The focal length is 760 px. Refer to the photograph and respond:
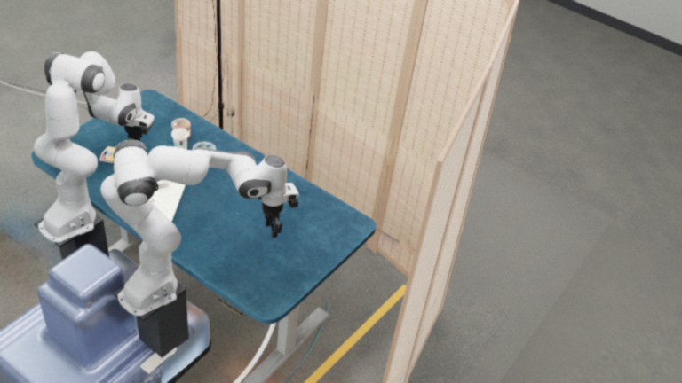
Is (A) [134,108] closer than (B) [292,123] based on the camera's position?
Yes

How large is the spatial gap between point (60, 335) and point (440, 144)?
174.0 centimetres

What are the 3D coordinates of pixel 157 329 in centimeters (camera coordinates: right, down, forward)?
(-69.8, 52.6, 290.1)

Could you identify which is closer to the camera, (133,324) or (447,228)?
(447,228)

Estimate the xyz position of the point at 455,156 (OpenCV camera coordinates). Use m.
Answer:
(0.339, -0.104, 2.267)

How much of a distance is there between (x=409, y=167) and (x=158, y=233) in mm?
1397

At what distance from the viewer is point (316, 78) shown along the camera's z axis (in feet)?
12.134

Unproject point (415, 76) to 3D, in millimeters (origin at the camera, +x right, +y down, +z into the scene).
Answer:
(321, -498, 3302)

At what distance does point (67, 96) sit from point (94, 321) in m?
0.847

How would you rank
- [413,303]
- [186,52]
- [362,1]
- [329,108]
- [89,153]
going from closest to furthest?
[413,303]
[89,153]
[362,1]
[329,108]
[186,52]

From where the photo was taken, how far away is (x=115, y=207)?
7.921ft

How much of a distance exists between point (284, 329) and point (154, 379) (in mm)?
605

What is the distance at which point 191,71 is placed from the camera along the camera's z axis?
4230 mm

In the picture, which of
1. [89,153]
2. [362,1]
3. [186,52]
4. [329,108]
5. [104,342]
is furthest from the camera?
[186,52]

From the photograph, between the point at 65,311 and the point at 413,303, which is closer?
the point at 413,303

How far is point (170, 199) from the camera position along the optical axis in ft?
10.484

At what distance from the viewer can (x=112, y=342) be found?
3.036 meters

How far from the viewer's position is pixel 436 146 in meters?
3.345

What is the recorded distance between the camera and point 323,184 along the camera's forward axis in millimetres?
4085

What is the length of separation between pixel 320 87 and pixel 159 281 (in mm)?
1393

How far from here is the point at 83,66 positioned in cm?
267.5

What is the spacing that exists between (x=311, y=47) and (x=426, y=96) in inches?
26.50

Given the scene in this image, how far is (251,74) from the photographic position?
3.967m
